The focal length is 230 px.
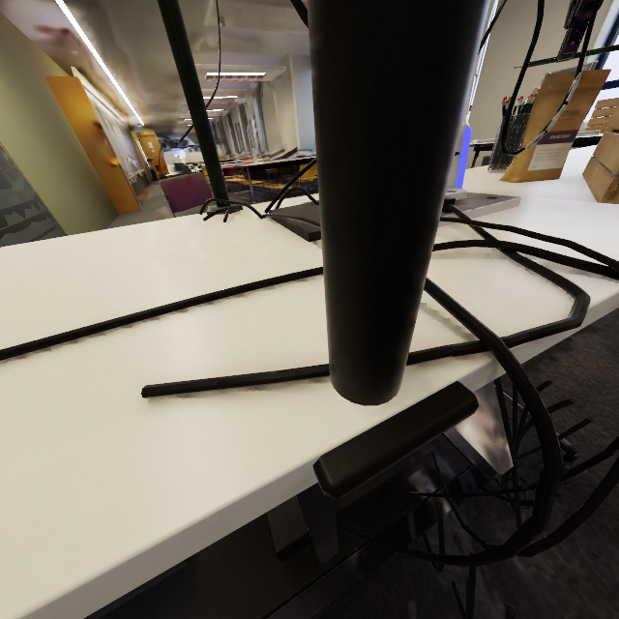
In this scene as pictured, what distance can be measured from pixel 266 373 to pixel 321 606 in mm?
662

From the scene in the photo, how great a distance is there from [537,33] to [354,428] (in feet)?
1.50

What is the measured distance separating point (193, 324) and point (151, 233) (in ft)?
1.15

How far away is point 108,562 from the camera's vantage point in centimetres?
6.6

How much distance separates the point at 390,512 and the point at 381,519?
29 millimetres

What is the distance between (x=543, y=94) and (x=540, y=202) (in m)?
0.38

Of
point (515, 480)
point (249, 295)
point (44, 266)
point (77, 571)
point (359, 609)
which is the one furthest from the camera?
point (359, 609)

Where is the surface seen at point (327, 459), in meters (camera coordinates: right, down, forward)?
(0.007, 0.056, 0.085)

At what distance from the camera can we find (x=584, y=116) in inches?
19.90

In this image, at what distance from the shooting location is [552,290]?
0.16m

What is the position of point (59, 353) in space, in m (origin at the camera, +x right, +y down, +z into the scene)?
(-0.165, 0.029, 0.149)

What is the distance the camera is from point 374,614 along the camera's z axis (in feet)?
1.64

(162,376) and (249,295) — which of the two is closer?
(162,376)

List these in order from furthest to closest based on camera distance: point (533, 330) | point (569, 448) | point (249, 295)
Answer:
1. point (569, 448)
2. point (249, 295)
3. point (533, 330)

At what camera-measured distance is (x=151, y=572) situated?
7.6 cm

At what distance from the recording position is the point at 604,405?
2.674 feet

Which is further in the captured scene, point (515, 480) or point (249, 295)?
point (515, 480)

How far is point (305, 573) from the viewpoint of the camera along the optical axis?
1.624 feet

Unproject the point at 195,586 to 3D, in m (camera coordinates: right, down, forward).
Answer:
(-0.249, 0.606, 0.494)

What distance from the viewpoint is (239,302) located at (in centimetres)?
18.2

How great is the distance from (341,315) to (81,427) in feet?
0.42

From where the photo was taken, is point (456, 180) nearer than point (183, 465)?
No

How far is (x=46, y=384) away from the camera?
5.00 inches
